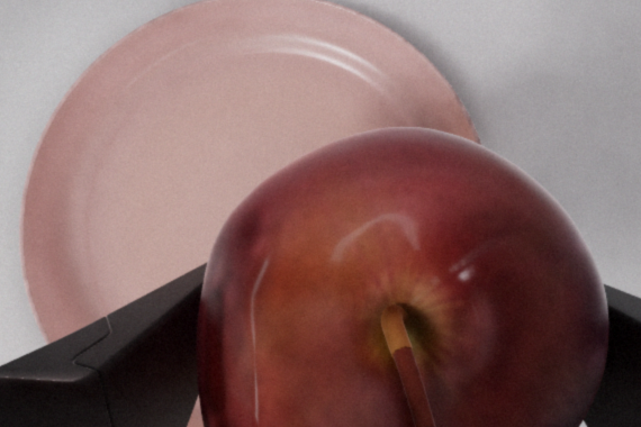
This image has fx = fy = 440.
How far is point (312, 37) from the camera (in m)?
0.215
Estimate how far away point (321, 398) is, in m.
0.062
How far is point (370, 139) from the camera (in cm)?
7.7
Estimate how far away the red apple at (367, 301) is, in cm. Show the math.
Physical size ≈ 6.4 cm
Edges: (200, 301), (606, 301)
Size in the image = 606 - 200 = 406 px
Distance from the camera = focal length × physical size / size in the image = 440 × 6.4 / 406 = 6.9 cm
